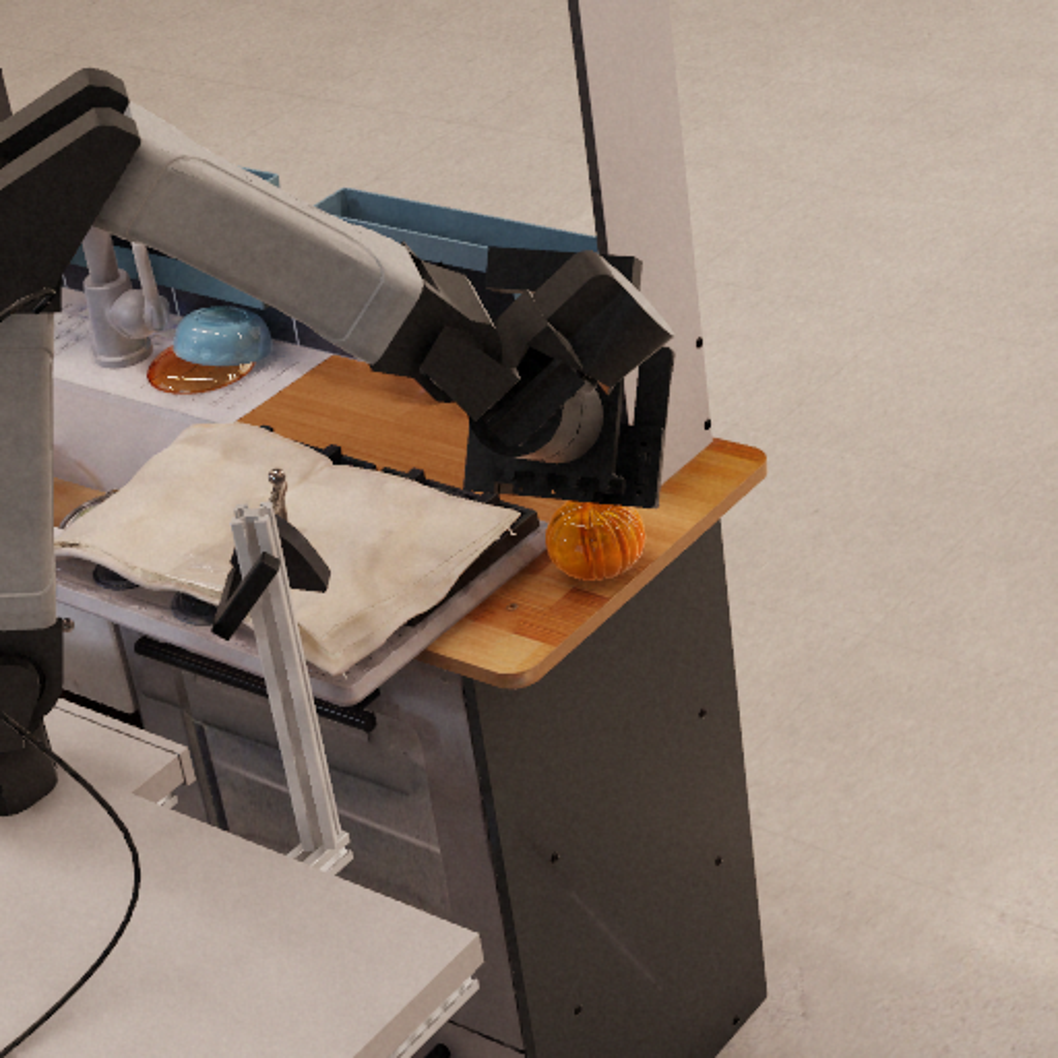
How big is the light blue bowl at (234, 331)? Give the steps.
True size ≈ 7.4 cm
Edges: (176, 335), (270, 335)
Apparent size = 270 - 176 = 94 px
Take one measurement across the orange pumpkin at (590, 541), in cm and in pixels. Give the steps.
True size ≈ 6.5 cm
Edges: (545, 537), (644, 546)
Apparent size = √((644 - 545)² + (546 - 537)²) = 99 px
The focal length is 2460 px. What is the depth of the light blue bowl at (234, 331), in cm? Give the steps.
Distance from the camera = focal length · true size / apparent size = 2460 · 7.4 / 94 = 193.7 cm
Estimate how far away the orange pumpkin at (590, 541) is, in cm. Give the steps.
Distance from the camera = focal length · true size / apparent size = 2460 · 6.5 / 99 = 161.5 cm
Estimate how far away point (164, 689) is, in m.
1.792
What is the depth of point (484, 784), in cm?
162.3
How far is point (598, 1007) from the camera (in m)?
1.802
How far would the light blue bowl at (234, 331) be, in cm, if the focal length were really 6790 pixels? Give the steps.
Distance from the camera = focal length · true size / apparent size = 6790 · 7.4 / 94 = 534.5 cm
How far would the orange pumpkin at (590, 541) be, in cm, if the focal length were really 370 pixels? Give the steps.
Distance from the camera = focal length · true size / apparent size = 370 · 6.5 / 99 = 24.3 cm
